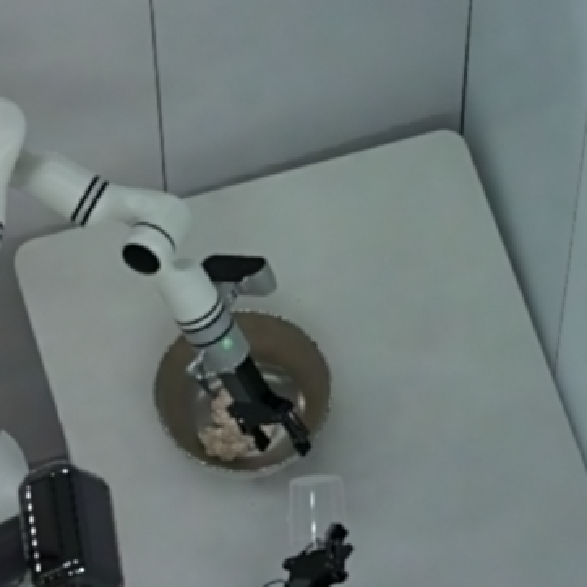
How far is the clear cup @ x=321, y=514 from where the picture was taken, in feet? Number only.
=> 14.0
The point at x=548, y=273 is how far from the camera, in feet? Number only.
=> 14.8
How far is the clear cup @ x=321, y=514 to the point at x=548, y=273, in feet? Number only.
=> 1.5
